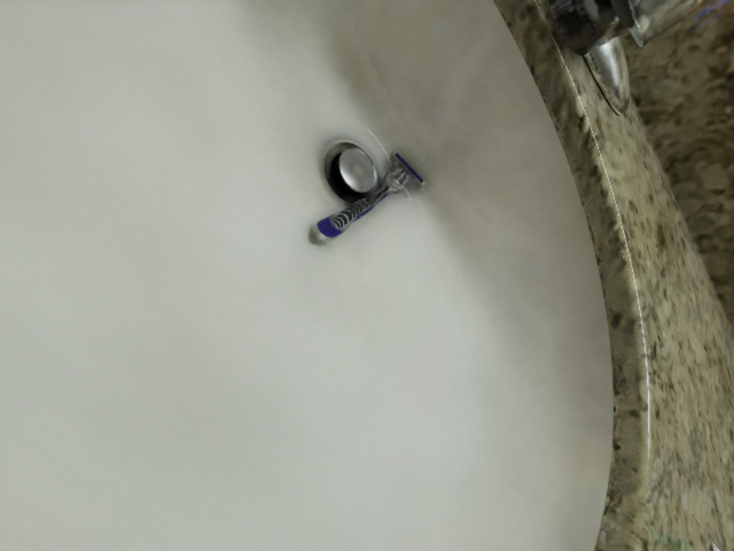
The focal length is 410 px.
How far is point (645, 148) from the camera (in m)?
0.33
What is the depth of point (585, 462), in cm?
25.9
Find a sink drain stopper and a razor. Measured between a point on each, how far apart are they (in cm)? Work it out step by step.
Sink drain stopper: at (350, 178), depth: about 31.8 cm
Razor: at (352, 212), depth: about 30.5 cm
Difference across the image: about 2.9 cm
Depth difference = 31.8 - 30.5 = 1.3 cm
Total distance = sqrt(difference across the image^2 + depth difference^2) = sqrt(2.9^2 + 1.3^2) = 3.2 cm
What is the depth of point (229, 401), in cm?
20.5
